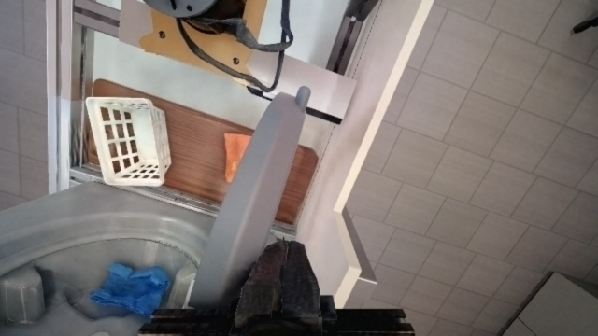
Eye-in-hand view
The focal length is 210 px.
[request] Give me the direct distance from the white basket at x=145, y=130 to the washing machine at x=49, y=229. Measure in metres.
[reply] 0.201m
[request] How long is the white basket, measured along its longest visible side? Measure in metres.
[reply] 0.147m
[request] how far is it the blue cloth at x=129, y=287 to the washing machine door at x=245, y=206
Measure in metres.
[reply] 0.399m
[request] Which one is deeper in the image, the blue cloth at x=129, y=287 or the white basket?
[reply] the white basket
